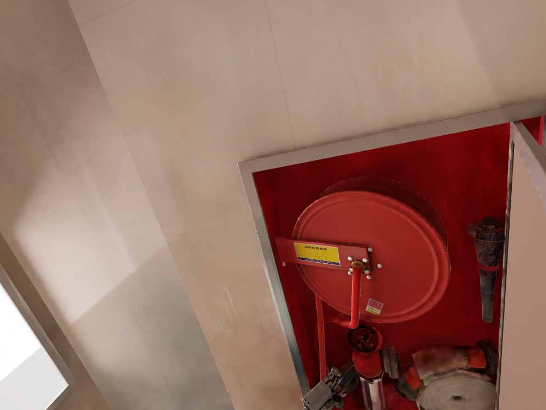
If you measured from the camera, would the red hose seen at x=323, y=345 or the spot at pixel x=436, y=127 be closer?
the spot at pixel x=436, y=127
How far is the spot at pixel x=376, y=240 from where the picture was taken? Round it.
0.67 m
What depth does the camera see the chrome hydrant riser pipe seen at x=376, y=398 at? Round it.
0.98 m
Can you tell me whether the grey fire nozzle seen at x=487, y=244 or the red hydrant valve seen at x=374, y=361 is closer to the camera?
the grey fire nozzle
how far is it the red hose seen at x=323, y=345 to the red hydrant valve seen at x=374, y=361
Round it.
0.20 m
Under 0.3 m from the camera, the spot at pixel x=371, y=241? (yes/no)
no
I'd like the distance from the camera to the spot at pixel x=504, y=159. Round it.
0.66 m
